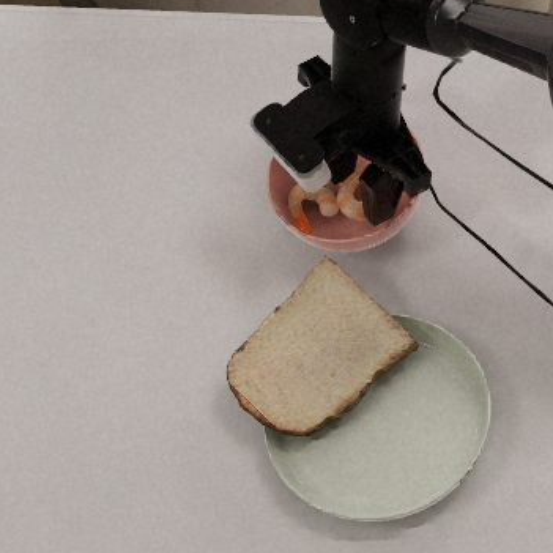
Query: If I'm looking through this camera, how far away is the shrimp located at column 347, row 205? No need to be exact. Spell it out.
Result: two hundred thirty-eight centimetres
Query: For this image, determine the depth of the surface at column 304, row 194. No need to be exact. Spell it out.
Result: two hundred thirty-nine centimetres
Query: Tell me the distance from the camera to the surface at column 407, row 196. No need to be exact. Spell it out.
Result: two hundred thirty-nine centimetres
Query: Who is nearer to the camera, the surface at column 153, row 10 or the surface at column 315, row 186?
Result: the surface at column 315, row 186
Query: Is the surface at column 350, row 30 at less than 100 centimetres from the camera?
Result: no
